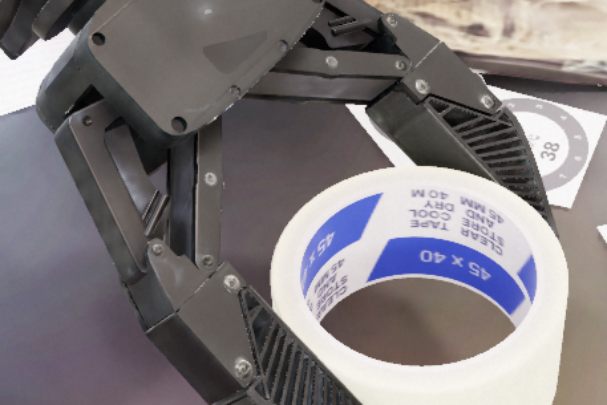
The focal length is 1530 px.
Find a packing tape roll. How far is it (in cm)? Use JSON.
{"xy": [476, 397], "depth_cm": 45.0}
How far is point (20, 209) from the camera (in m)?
0.638
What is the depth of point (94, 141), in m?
0.458
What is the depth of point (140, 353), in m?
0.584
